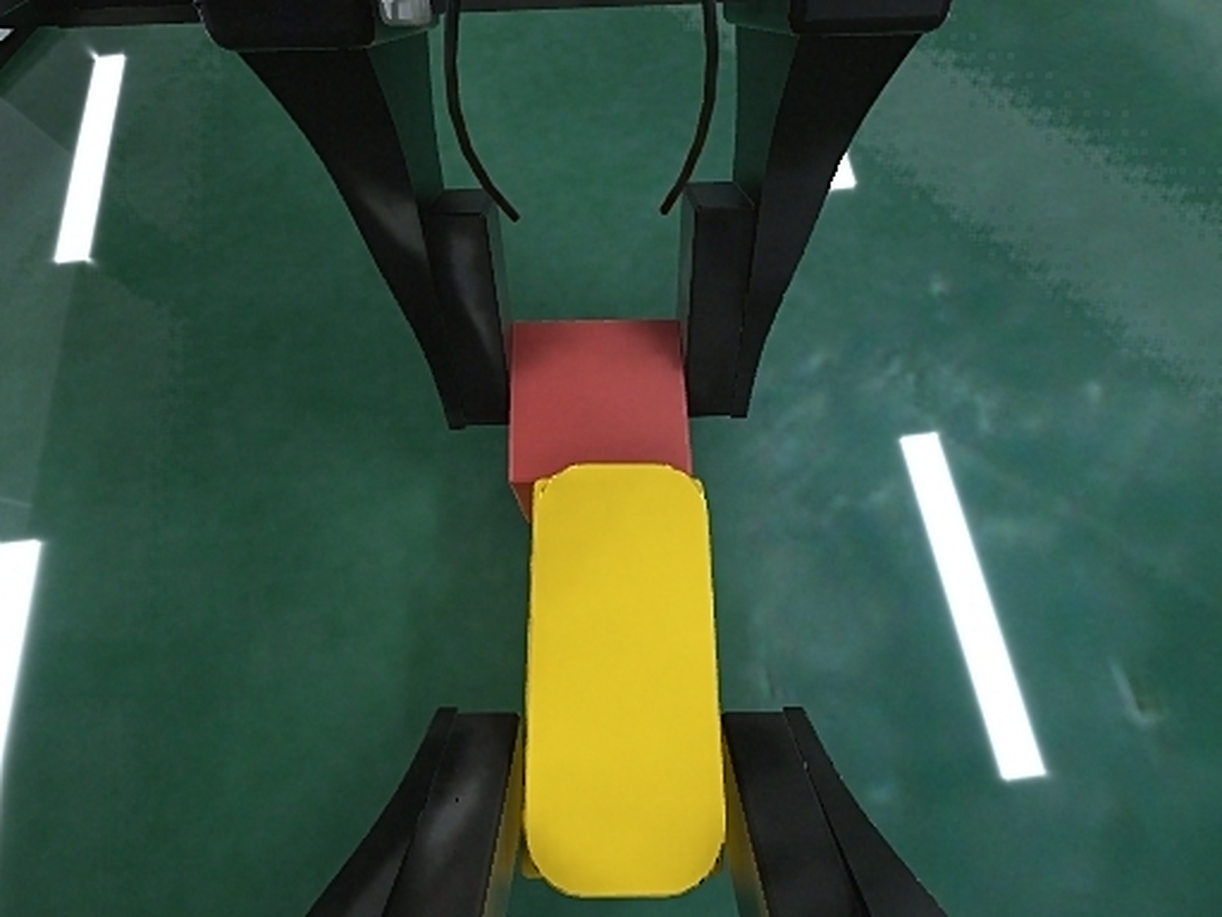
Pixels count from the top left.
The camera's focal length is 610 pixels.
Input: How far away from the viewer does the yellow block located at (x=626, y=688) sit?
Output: about 8.5 centimeters
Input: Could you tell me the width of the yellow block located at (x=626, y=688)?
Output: about 2.7 centimeters
